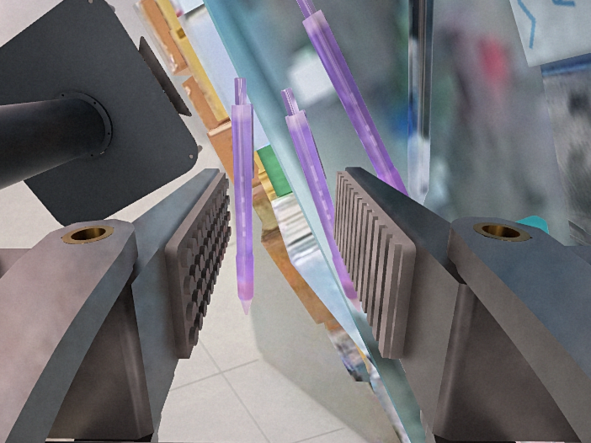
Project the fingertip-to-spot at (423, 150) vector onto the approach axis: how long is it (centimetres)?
7.5 centimeters.

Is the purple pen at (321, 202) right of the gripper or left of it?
Right.

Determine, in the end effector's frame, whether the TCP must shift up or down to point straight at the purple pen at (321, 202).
Down.

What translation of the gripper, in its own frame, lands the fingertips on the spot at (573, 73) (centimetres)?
13.0 centimeters right, 4.2 centimeters up, 6.3 centimeters forward.

